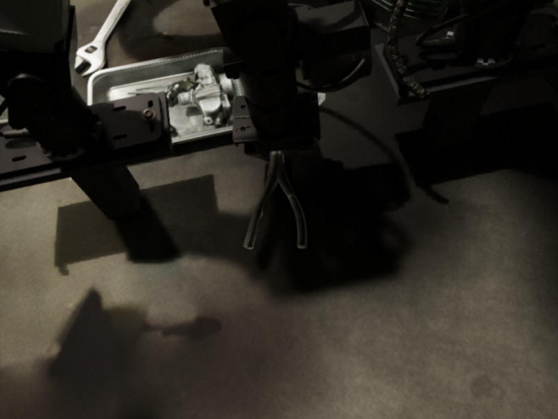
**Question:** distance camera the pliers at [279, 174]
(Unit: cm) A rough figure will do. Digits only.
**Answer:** 61

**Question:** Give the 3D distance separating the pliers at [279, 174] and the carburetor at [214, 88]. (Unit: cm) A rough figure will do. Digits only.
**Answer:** 16

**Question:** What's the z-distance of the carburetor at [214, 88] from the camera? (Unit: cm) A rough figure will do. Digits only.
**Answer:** 63

